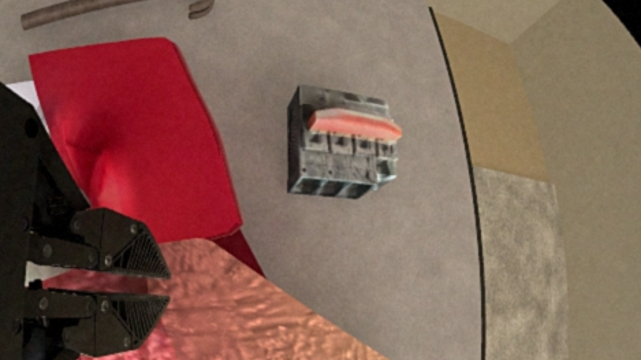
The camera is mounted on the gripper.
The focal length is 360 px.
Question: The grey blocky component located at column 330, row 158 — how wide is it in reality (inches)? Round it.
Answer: About 4 in

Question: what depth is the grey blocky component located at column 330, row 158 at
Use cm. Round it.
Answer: About 33 cm

